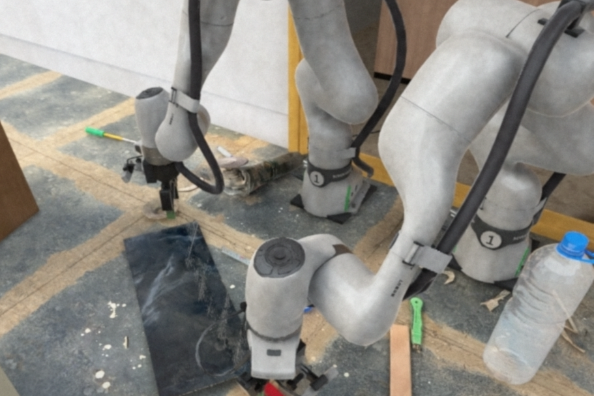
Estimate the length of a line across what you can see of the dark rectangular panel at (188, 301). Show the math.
Real size ≈ 19.9 cm
Endpoints: (140, 313), (228, 293)
Size in the image = √((228 − 140)² + (313 − 293)²) = 90 px
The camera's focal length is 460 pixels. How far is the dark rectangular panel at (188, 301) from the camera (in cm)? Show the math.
Depth = focal length × real size / size in the image = 460 × 19.9 / 90 = 101.7 cm
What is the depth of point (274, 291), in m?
0.60
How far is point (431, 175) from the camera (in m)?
0.56
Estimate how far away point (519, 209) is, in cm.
93.0
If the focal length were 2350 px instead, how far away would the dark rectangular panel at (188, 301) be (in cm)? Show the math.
Depth = focal length × real size / size in the image = 2350 × 19.9 / 90 = 519.6 cm
